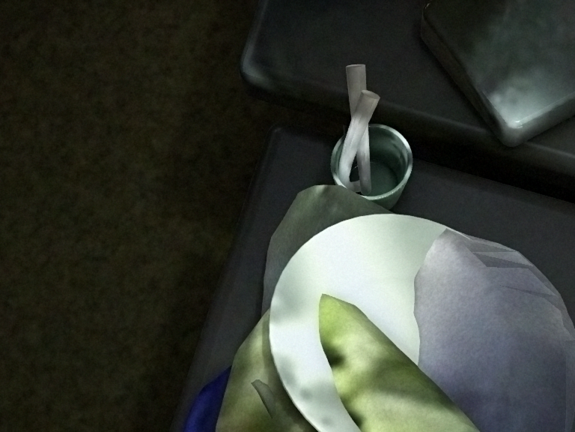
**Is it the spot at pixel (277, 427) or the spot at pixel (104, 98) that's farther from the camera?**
The spot at pixel (104, 98), by depth.

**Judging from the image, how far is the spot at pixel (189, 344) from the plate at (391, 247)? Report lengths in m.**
Looks like 0.59 m.

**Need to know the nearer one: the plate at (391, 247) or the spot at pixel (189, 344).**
The nearer one is the plate at (391, 247).

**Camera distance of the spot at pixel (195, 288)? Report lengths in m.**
Roughly 2.08 m.

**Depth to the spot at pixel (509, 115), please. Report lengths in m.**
Depth: 1.60 m.

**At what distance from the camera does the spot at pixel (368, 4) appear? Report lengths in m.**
Its depth is about 1.68 m.

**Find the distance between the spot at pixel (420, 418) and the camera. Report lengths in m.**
I'd estimate 1.43 m.

